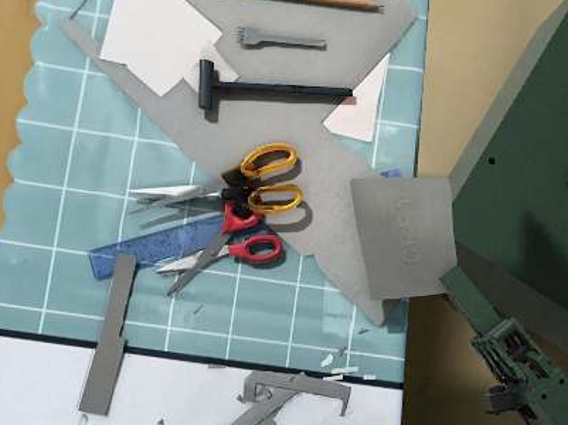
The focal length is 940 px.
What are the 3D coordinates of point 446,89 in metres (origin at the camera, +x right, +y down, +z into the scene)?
(0.326, -0.246, 1.872)

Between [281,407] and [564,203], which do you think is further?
[564,203]

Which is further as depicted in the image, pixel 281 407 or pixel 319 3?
pixel 319 3

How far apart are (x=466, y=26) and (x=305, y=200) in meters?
1.060

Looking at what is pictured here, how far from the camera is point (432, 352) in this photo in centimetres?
177.9

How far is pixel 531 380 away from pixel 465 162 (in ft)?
2.733

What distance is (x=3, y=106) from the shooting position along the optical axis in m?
0.963

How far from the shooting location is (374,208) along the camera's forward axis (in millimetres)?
940

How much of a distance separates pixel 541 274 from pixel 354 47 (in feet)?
2.182

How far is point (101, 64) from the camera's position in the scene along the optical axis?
38.44 inches

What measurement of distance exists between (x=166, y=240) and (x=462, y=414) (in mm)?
997

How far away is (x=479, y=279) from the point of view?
5.370 feet

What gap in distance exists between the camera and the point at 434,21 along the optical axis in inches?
74.60

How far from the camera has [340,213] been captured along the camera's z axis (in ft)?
3.178

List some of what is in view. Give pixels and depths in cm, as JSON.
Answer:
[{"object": "grey embossed sheet", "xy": [415, 244], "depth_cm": 93.7}, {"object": "long grey strip", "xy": [102, 374], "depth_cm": 92.3}, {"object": "red-handled scissors", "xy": [214, 251], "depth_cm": 94.8}, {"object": "blue ruler", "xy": [172, 237], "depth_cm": 95.2}, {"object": "orange-handled scissors", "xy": [194, 191], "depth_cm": 94.8}]

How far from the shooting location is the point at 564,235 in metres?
1.515

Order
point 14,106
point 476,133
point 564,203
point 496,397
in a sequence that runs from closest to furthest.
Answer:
point 496,397 < point 14,106 < point 564,203 < point 476,133

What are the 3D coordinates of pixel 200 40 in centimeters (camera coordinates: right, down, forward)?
(-8.7, -17.9, 98.7)
